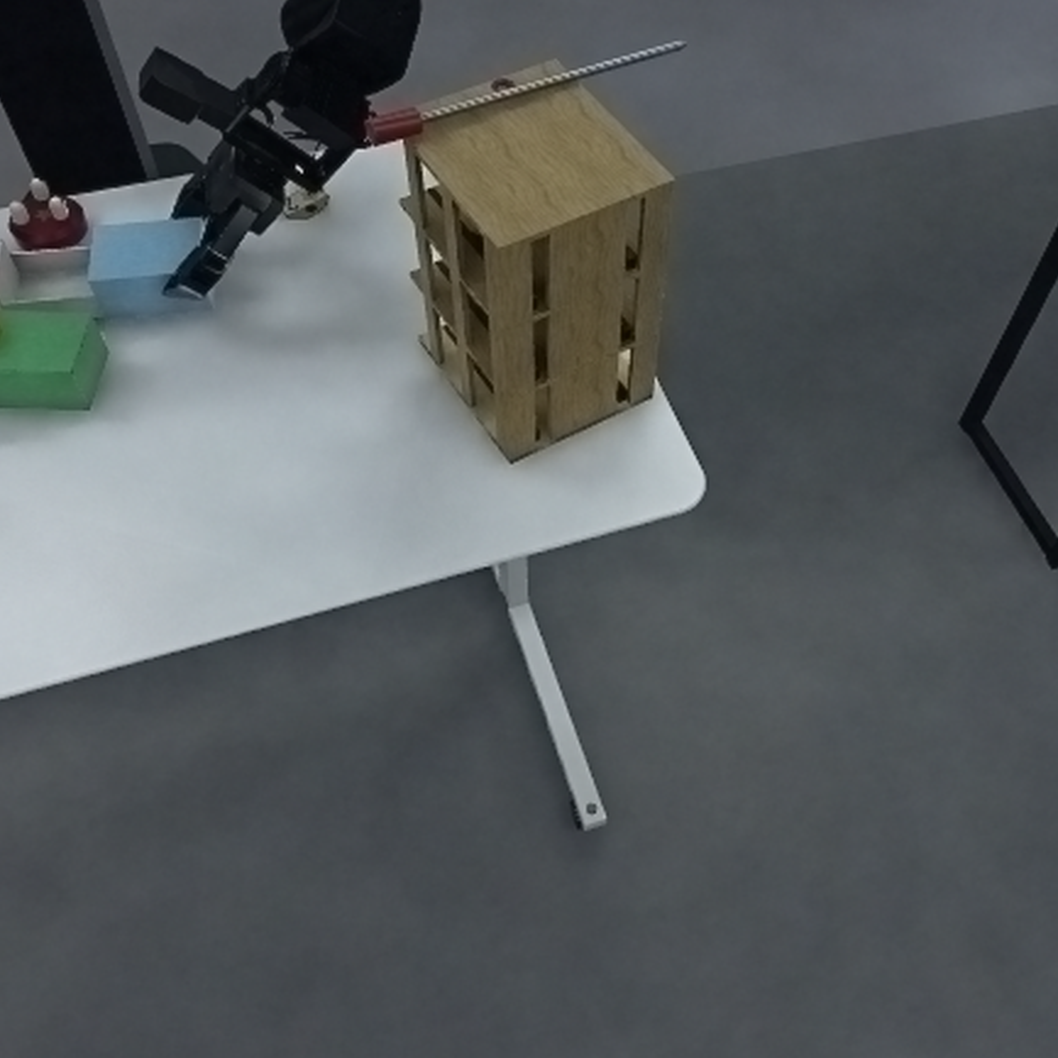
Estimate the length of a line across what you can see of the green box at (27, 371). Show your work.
Real size ≈ 9.1 cm
Endpoints: (26, 407), (29, 310)
Apparent size = √((29 - 26)² + (407 - 310)²) = 97 px
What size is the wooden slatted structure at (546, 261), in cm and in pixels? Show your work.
Real size ≈ 30.0 cm
Endpoints: (523, 95), (571, 436)
Apparent size = √((571 - 523)² + (436 - 95)²) = 344 px
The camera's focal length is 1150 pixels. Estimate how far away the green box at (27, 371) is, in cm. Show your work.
Distance from the camera = focal length × real size / apparent size = 1150 × 9.1 / 97 = 107.9 cm
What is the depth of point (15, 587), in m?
0.974
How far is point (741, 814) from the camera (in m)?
1.721
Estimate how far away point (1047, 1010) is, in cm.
158.8
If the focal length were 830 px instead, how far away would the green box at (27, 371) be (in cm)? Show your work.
Distance from the camera = focal length × real size / apparent size = 830 × 9.1 / 97 = 77.9 cm
